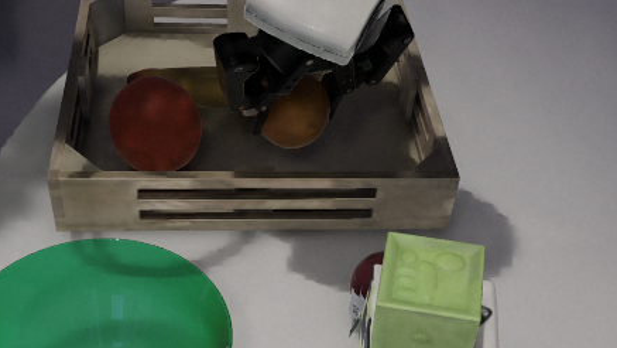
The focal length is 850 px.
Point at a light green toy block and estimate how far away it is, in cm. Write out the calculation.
Location: (427, 337)
Opposite edges: (377, 296), (481, 313)
Span in the image = sqrt((481 - 377)**2 + (313 - 296)**2) = 105 px
Real span ~ 5.4 cm
Distance from the camera = focal length * real span / span in the image = 850 * 5.4 / 105 = 43.7 cm
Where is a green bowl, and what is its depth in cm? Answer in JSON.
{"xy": [105, 319], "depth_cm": 54.5}
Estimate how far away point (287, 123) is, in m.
0.625
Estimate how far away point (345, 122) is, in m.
0.748
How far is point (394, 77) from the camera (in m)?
0.802
